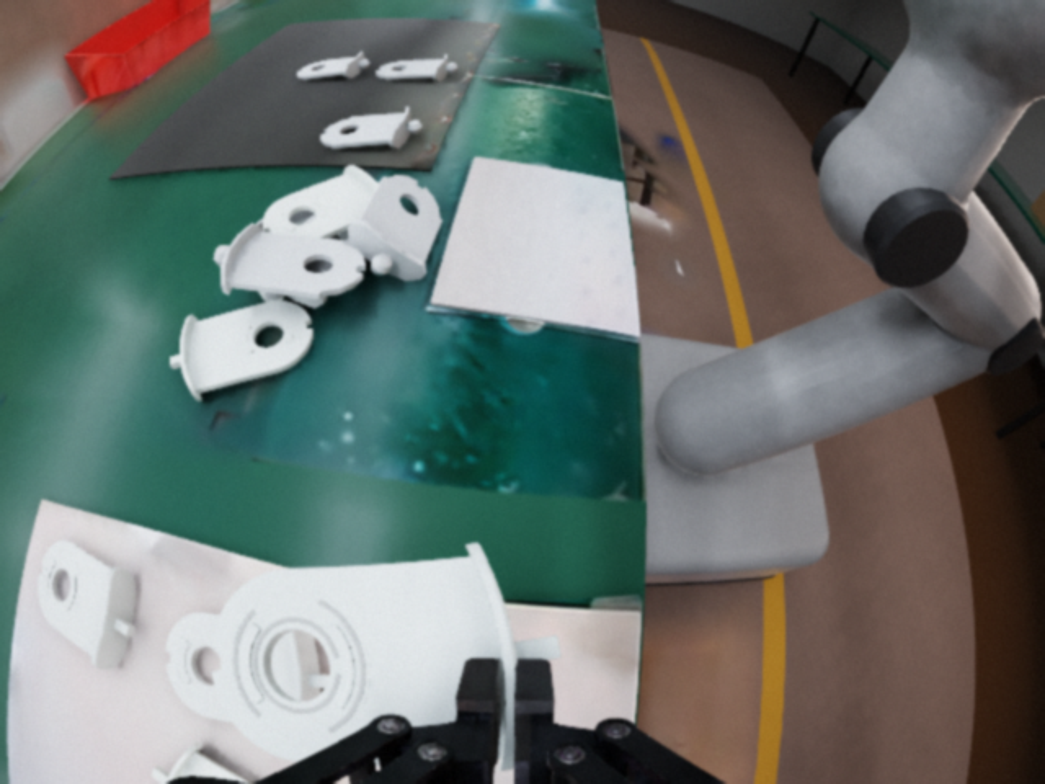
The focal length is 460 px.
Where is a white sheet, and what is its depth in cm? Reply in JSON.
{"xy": [511, 221], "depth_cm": 32.6}
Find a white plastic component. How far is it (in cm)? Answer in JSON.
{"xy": [255, 265], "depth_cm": 23.1}
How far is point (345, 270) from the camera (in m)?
0.248
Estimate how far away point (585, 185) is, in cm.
36.3
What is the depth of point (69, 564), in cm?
15.6
